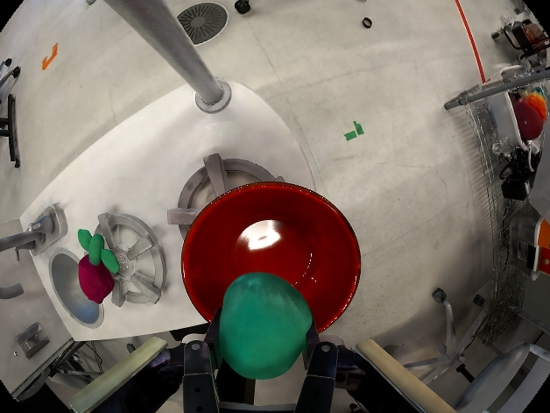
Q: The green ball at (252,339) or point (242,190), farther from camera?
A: point (242,190)
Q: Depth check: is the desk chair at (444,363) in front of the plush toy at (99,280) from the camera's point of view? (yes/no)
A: no
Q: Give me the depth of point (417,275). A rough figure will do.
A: 73 cm
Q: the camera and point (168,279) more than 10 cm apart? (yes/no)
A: yes
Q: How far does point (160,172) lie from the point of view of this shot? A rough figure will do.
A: 25 cm
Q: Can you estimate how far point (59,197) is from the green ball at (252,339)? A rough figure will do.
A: 39 cm
